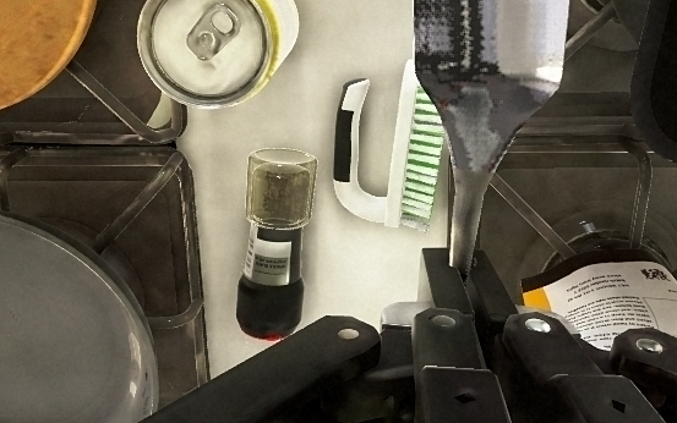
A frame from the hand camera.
What's the 3D distance point (146, 169) to the pepper grinder at (260, 296)?
Options: 11.8 centimetres | 23.2 centimetres
11.8 centimetres
What's the 3D distance point (593, 356) to point (344, 223)?
Options: 31.6 centimetres | 16.0 centimetres
31.6 centimetres
What's the 3D distance point (233, 150) to point (385, 346)?
Options: 31.3 centimetres | 46.7 centimetres
31.3 centimetres
What's the 3D distance point (508, 155) to point (55, 58)?
Options: 15.0 centimetres | 53.4 centimetres | 28.3 centimetres
28.3 centimetres
